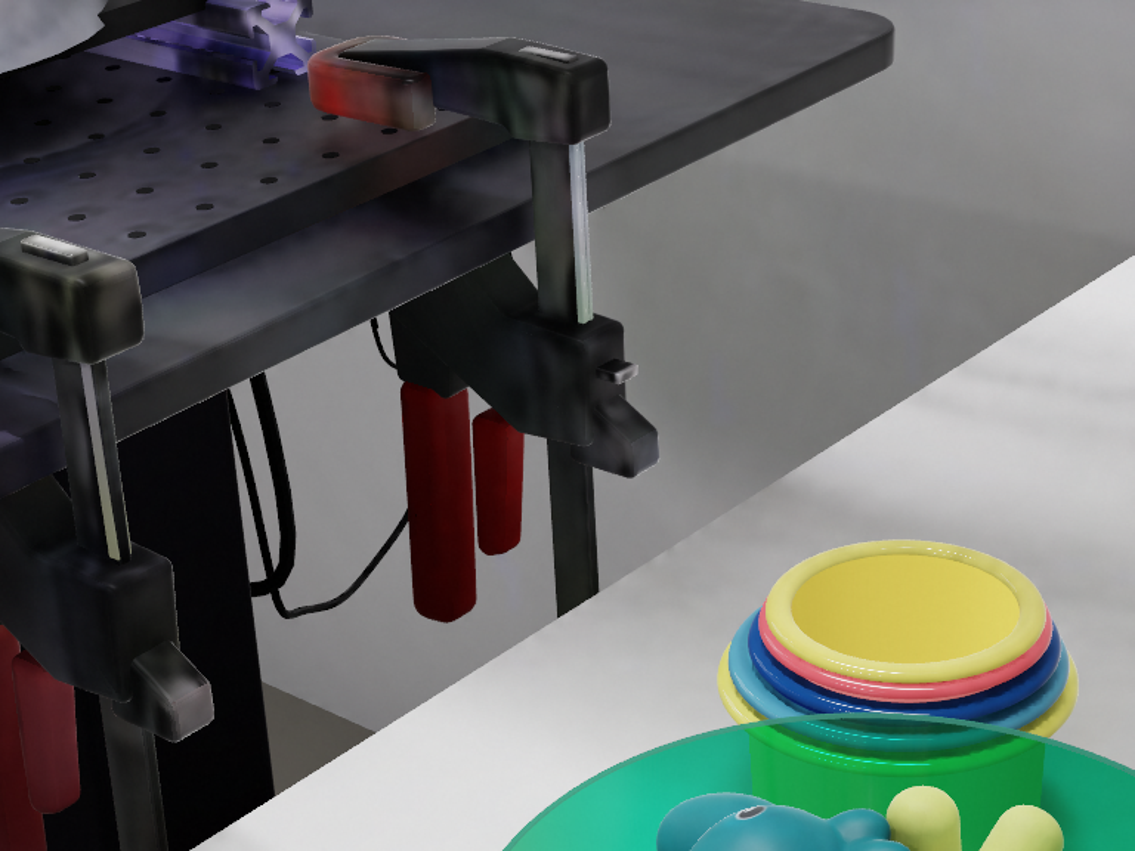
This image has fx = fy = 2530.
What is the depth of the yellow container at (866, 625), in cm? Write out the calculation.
Real size: about 6.5 cm
Opposite edges: (765, 610), (1045, 610)
Size in the image = 1045 - 765 = 280 px
Depth = focal length * real size / size in the image = 2530 * 6.5 / 280 = 58.7 cm
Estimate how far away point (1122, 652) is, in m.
0.70
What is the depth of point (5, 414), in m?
0.62
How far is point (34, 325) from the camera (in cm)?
59.4
